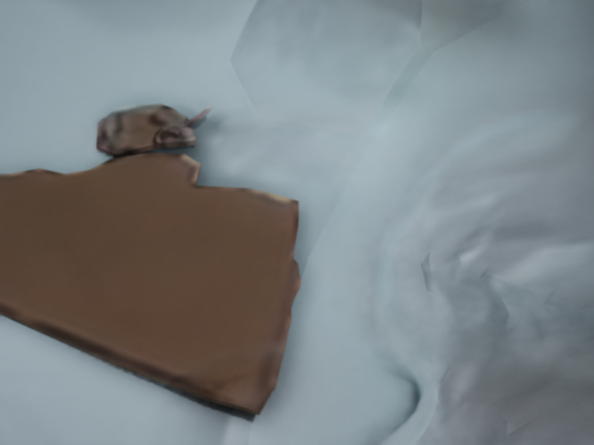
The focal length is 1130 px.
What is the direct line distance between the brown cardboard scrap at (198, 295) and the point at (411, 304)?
approx. 91 millimeters

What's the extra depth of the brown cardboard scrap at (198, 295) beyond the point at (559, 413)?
approx. 87 millimeters

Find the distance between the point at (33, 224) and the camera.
approx. 501 millimeters

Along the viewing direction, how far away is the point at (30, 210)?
approx. 505 millimeters

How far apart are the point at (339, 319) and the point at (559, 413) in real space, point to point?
approx. 118 millimeters

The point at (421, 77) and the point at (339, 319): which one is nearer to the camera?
the point at (339, 319)

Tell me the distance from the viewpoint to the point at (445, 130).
approx. 550 millimeters

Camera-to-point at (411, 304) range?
approx. 472 millimeters

